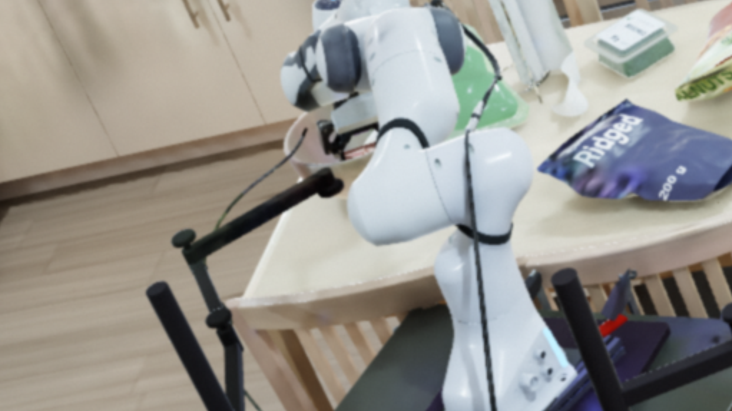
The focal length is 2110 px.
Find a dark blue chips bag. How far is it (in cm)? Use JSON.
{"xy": [636, 166], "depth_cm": 335.1}
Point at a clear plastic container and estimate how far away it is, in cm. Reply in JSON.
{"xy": [643, 36], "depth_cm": 373.4}
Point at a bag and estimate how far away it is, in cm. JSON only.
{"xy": [724, 53], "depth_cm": 343.7}
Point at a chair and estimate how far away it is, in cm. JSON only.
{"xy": [291, 312], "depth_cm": 334.5}
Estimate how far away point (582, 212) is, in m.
3.440
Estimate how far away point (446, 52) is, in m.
3.034
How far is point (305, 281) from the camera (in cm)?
357.8
